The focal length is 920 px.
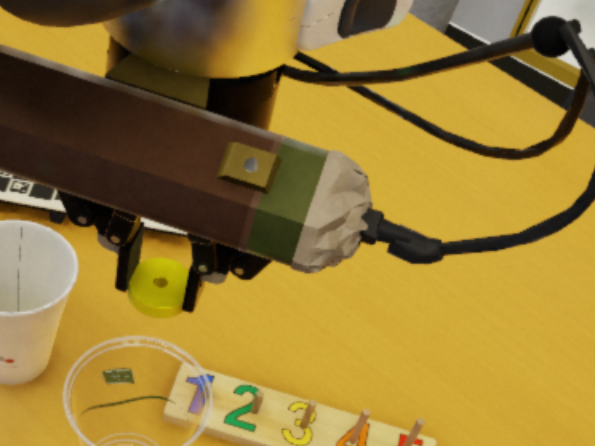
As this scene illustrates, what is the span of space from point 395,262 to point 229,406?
247 mm

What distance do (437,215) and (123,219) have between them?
54.0cm

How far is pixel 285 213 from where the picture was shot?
312 millimetres

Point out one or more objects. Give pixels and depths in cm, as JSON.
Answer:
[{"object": "wooden number board", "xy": [307, 422], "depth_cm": 70.9}, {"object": "clear plastic cup", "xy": [128, 422], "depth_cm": 67.1}, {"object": "white cup", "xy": [31, 280], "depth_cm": 70.4}]

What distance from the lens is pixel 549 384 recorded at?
81.6 cm

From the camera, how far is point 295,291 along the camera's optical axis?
2.719 feet

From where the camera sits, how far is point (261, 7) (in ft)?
1.09

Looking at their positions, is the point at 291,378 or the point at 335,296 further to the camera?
the point at 335,296

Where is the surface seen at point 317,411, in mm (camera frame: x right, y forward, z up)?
(16, 729, -149)

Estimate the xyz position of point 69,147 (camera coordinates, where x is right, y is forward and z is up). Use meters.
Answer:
(-0.077, 0.313, 0.026)

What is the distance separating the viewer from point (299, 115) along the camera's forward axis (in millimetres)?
1012

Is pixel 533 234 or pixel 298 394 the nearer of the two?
pixel 533 234

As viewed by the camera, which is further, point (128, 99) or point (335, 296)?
point (335, 296)

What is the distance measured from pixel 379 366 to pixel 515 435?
0.13m

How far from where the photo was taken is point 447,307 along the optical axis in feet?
2.81

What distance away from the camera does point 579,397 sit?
0.81 metres

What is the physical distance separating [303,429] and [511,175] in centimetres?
43.8

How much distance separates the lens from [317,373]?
2.525ft
